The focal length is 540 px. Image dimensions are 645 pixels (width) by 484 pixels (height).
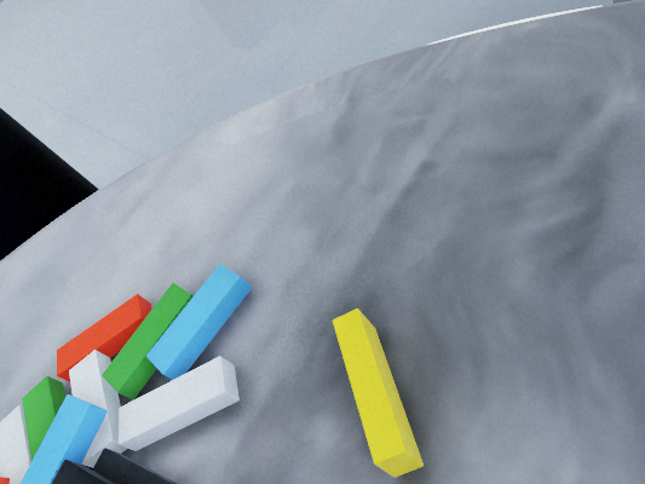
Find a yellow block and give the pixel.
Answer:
(401,457)

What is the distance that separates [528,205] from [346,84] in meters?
0.131

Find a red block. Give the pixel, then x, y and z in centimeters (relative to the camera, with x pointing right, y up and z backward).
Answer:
(117,324), at (-9.6, -3.9, -24.9)

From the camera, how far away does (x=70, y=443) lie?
206 millimetres

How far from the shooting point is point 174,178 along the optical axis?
0.316m

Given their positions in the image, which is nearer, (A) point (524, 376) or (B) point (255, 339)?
(A) point (524, 376)

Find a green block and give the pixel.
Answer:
(134,376)

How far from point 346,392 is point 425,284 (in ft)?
0.157

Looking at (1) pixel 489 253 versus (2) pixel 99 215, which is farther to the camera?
(2) pixel 99 215

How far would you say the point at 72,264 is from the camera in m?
0.317

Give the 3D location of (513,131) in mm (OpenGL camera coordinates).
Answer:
(76, 44, -219)

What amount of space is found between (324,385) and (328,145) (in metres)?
0.123

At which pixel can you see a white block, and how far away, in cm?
(159, 421), 20.6 cm

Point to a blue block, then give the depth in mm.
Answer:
[80, 430], 209 mm

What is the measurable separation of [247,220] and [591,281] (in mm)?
153

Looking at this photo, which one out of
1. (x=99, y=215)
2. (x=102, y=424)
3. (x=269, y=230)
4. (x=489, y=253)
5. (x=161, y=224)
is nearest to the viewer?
(x=489, y=253)

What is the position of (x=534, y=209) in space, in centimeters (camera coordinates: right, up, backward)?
(7.5, 1.1, -19.5)

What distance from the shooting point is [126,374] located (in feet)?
0.750

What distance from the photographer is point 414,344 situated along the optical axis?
0.614 feet

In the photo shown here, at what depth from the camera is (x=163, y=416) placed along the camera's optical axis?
0.676 feet

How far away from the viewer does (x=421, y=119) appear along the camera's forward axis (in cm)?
24.8

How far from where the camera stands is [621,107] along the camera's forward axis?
203 mm
